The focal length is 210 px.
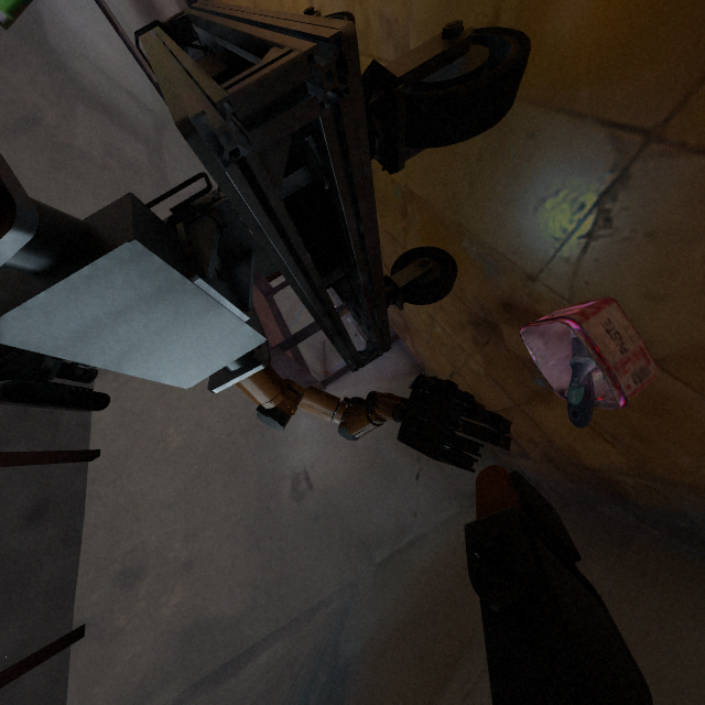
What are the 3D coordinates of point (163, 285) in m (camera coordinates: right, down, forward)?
(-0.329, -0.116, 0.365)

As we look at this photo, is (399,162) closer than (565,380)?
Yes

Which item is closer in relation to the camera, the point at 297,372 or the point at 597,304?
the point at 597,304

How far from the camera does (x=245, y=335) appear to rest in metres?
0.545

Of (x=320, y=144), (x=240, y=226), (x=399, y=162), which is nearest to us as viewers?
(x=320, y=144)

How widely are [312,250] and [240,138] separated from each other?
1.415 feet

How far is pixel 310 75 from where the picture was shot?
14.3cm

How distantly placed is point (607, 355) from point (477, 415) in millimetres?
194

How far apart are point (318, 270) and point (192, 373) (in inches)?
17.79

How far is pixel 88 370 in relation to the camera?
1.603 ft

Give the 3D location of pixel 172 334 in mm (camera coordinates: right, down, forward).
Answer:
(-380, -38, 443)

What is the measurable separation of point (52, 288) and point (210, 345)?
9.55 inches

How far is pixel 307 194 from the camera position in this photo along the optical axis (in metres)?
0.432

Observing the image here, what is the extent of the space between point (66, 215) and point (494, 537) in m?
0.614

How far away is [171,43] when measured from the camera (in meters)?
0.266

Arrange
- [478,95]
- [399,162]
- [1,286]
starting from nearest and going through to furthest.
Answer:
[478,95], [399,162], [1,286]

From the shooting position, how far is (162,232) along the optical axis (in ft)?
1.275

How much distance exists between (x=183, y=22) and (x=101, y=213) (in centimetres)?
39.1

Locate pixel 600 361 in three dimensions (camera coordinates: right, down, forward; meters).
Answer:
(0.347, 0.013, 0.293)

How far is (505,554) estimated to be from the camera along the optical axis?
0.200 ft

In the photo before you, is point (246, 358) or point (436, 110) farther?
point (246, 358)

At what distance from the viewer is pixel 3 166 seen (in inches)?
9.28

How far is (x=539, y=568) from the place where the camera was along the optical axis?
0.185ft
